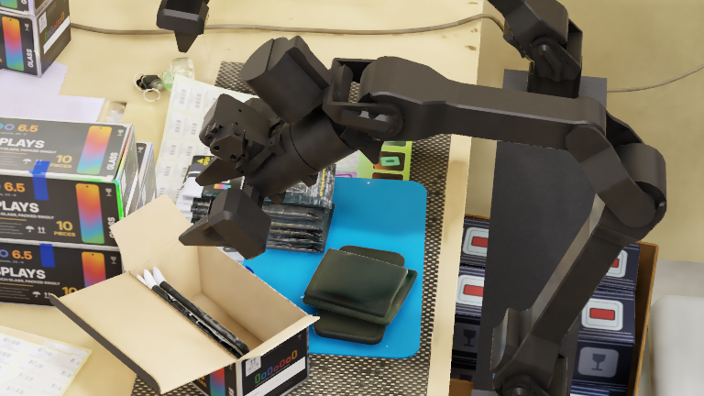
[request] For the black wallet seen at (x=335, y=288) and the spot at (x=398, y=103), whose distance to the camera is larger?
[reply] The black wallet seen at (x=335, y=288)
[request] For the spot at (x=568, y=126) and the spot at (x=381, y=331), whose distance to the camera is larger?
[reply] The spot at (x=381, y=331)
[request] For the spot at (x=419, y=337) and the spot at (x=562, y=136), whose distance to the camera is larger?
[reply] The spot at (x=419, y=337)
[request] The spot at (x=562, y=136) and the spot at (x=381, y=331): distance?
[reply] About 0.47 m
